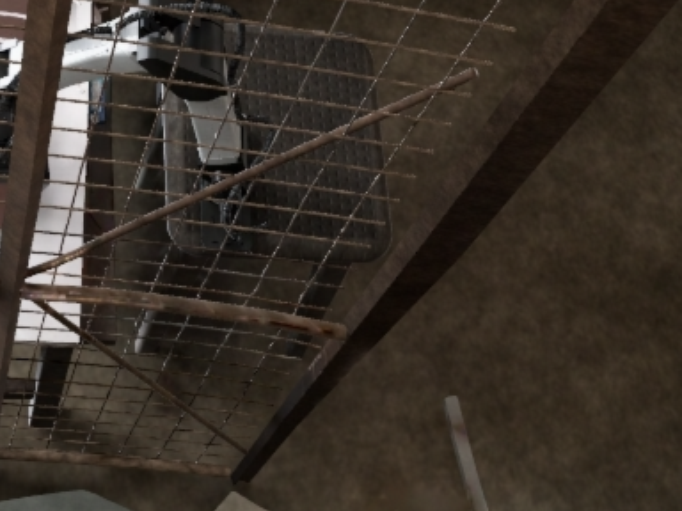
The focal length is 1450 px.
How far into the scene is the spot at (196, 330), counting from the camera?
roughly 8.5 ft

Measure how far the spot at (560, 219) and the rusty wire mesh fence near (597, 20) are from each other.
roughly 5.5 ft

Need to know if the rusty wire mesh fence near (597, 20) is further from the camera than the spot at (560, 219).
no

